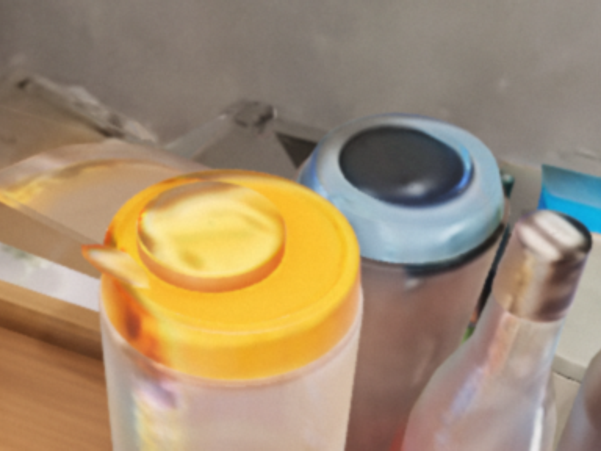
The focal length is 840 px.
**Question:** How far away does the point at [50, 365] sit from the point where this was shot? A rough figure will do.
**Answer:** About 59cm.

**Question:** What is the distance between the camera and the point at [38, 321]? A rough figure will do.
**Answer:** About 59cm.

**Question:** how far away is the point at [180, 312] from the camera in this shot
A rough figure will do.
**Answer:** About 30cm.

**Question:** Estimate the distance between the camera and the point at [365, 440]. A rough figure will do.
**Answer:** About 54cm.

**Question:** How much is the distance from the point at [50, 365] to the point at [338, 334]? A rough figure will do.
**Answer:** About 33cm.

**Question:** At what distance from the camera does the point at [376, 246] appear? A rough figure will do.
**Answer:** About 42cm.

